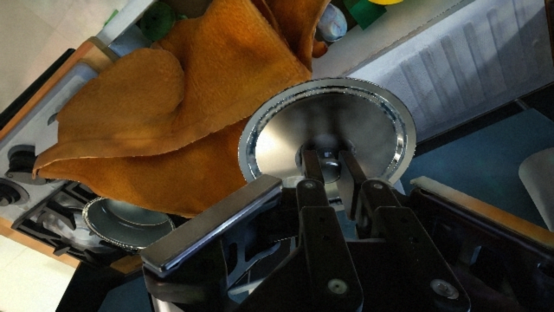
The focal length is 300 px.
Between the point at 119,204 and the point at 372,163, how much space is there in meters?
0.310

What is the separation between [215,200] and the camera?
1.049 ft

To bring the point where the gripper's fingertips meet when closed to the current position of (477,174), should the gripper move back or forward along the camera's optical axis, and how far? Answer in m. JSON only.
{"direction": "forward", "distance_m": 0.060}

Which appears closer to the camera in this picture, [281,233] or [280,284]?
[280,284]

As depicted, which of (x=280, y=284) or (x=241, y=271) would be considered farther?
(x=241, y=271)

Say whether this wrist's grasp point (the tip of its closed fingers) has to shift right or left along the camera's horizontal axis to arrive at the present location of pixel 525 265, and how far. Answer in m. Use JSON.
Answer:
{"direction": "right", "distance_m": 0.042}

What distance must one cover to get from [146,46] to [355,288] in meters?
0.342

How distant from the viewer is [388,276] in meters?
0.085

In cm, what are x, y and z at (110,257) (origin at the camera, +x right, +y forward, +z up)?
(-26.1, 47.1, -15.9)

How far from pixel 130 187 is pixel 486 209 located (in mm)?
285

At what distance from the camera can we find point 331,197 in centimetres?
20.0

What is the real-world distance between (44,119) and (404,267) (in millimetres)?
357

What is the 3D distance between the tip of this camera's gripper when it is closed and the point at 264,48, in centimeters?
15.6

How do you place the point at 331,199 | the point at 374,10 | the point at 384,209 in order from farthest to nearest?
the point at 374,10
the point at 331,199
the point at 384,209

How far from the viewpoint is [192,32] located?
29.5 cm

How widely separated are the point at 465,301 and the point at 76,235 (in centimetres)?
48.7

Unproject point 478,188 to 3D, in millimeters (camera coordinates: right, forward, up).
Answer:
(149, 223, -24)

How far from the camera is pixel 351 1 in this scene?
0.316 metres

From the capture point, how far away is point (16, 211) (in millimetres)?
407

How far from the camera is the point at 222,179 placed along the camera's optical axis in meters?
0.332

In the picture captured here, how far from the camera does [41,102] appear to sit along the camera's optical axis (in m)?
0.302

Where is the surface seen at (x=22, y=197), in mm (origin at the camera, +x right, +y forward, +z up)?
(-323, 383, -52)

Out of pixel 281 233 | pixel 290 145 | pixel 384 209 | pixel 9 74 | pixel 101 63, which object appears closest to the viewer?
pixel 384 209

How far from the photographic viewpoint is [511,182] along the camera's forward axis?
0.694 ft

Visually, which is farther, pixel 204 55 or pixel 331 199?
pixel 204 55

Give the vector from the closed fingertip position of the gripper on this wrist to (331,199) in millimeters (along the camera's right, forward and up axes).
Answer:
(9, 31, -25)

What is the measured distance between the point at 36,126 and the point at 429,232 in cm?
36.9
